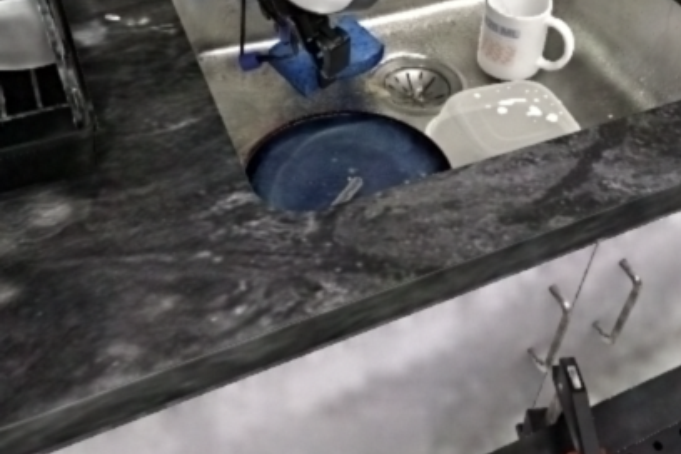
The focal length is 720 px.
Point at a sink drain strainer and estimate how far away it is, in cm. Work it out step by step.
Pixel: (399, 89)
Endpoints: (370, 89), (448, 89)
Size in pixels = 448 − 370 = 78 px
Physical size ≈ 10.0 cm
Distance = focal length × physical size / size in pixels = 720 × 10.0 / 78 = 92.3 cm
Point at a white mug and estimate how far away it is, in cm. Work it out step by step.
Pixel: (528, 25)
Endpoints: (480, 30), (570, 30)
Size in pixels = 570 − 480 = 90 px
Physical size ≈ 10.9 cm
Distance = focal length × physical size / size in pixels = 720 × 10.9 / 90 = 87.2 cm
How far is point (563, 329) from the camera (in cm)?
61.8
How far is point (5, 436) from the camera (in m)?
0.41
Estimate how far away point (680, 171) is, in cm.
60.1
